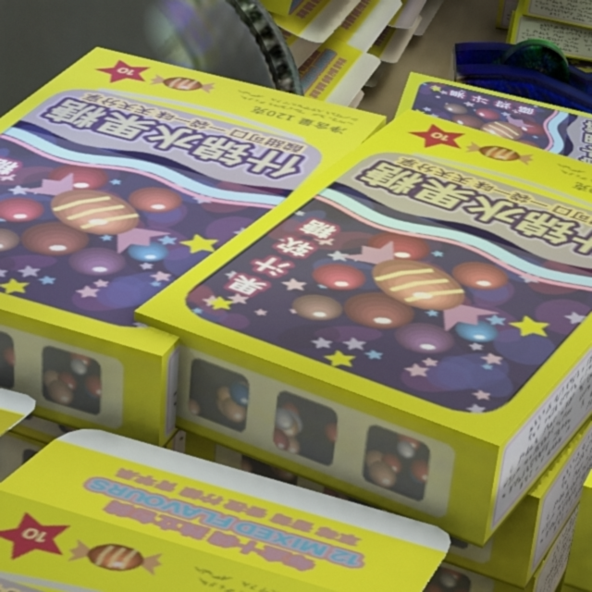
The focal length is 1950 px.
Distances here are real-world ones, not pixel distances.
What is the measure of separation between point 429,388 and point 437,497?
1.00 inches

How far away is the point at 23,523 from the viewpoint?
0.424 m

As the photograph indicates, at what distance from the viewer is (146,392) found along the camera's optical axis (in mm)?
468

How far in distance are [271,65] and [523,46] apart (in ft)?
1.438

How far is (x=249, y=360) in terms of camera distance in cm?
46.1

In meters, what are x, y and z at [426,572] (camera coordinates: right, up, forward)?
(0.028, -0.060, 0.424)

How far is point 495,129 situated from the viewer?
101.3cm

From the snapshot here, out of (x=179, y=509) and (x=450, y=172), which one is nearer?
(x=179, y=509)

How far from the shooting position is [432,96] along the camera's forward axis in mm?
1036

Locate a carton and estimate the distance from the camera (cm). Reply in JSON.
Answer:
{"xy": [437, 311], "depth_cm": 48.5}

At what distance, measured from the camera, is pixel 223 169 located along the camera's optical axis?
0.545 metres

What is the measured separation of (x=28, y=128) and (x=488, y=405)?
0.179 m

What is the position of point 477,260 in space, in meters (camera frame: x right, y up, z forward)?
(0.047, 0.009, 0.510)

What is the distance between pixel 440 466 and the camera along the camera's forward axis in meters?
0.446

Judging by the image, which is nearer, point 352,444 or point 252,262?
point 352,444

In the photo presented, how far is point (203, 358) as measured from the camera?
1.534ft

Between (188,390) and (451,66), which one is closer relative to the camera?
(188,390)

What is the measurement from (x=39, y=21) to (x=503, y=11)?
0.600 meters
